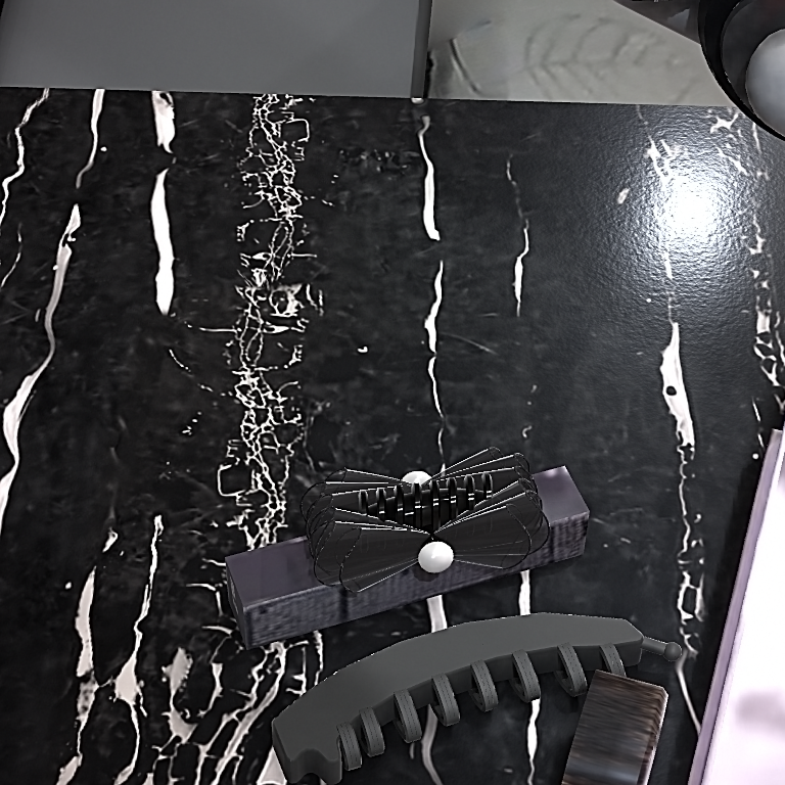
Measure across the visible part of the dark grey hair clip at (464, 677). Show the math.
True size ≈ 11.4 cm
Edge pixels: (272, 747), (625, 619)
Size in pixels = √((625 − 272)² + (747 − 619)²) = 375 px
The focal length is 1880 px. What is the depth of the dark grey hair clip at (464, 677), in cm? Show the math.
Distance from the camera = focal length × true size / size in pixels = 1880 × 11.4 / 375 = 57.2 cm
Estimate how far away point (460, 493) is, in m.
0.568
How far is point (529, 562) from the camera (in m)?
0.603
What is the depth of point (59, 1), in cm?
124.8
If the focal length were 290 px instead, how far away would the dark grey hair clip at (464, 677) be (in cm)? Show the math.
Distance from the camera = focal length × true size / size in pixels = 290 × 11.4 / 375 = 8.8 cm
